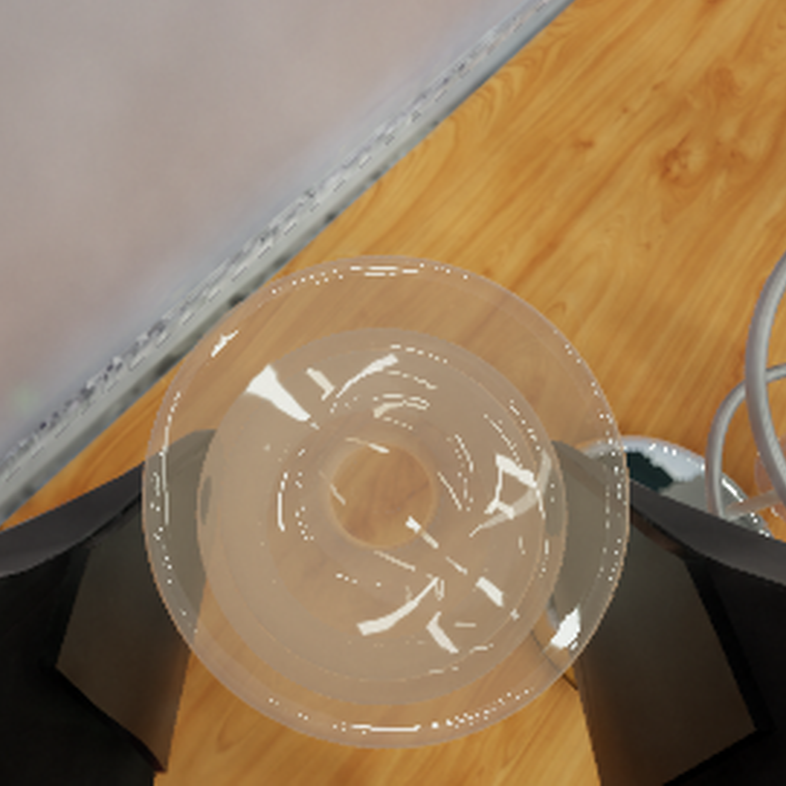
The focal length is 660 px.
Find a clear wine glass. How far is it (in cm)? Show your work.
Location: (465, 462)
Edges: (385, 255), (385, 748)
Apparent size = 748 - 255 = 493 px
Actual size ~ 5.5 cm
Depth = focal length * actual size / apparent size = 660 * 5.5 / 493 = 7.4 cm
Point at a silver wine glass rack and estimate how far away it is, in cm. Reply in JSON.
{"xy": [645, 459], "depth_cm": 36.3}
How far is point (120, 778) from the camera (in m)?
0.097
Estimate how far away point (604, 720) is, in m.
0.106
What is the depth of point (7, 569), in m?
0.071
